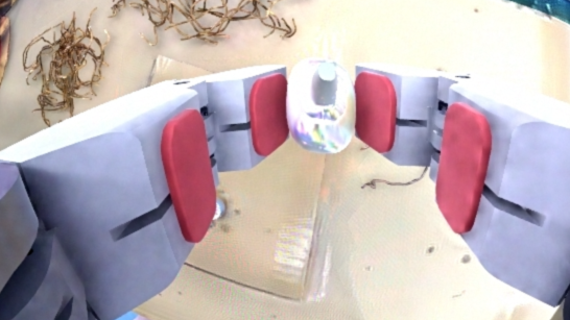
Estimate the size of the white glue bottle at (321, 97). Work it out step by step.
Real size ≈ 3.8 cm
Opposite edges: (321, 58), (321, 153)
Size in pixels = 153 − 58 = 95 px
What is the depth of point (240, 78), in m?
0.10
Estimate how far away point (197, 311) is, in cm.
21.6
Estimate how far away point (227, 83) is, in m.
0.10
